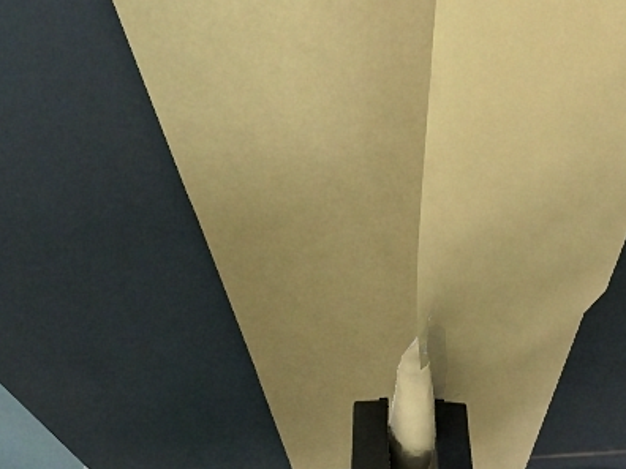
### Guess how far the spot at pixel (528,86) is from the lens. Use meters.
Approximately 0.077 m.

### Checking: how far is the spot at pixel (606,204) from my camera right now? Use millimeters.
Approximately 113 mm.

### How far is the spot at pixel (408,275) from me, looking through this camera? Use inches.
Approximately 9.5 in.

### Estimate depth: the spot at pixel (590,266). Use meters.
Approximately 0.127 m.

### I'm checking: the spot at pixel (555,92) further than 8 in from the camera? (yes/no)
No.

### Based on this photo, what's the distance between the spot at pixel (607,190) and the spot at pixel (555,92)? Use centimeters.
Approximately 4.1 cm.

